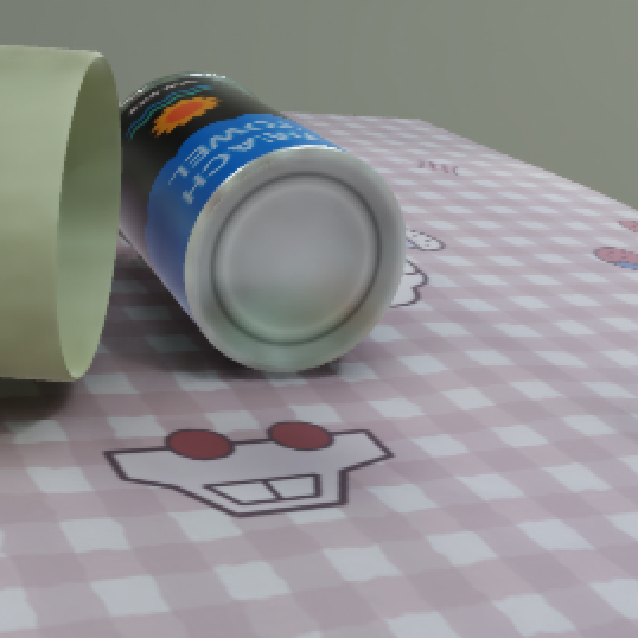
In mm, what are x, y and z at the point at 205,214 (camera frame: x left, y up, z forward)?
(30, 28, 313)

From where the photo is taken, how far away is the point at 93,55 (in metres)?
0.279

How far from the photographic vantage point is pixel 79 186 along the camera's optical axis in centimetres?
32.9

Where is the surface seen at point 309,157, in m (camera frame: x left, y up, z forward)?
(0.003, 0.044, 0.321)

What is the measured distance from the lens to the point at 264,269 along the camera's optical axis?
1.075ft

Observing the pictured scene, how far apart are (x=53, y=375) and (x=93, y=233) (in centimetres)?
6.2

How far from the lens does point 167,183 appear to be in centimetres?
34.1

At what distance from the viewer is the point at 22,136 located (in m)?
0.255

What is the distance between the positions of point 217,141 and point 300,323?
0.186 ft

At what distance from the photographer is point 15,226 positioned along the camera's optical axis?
9.97 inches

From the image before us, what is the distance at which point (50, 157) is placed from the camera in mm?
254

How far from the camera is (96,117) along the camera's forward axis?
318 millimetres

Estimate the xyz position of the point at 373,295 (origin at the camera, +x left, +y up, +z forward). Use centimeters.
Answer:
(-1.5, 0.7, 34.4)

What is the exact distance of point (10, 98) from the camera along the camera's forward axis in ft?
0.851
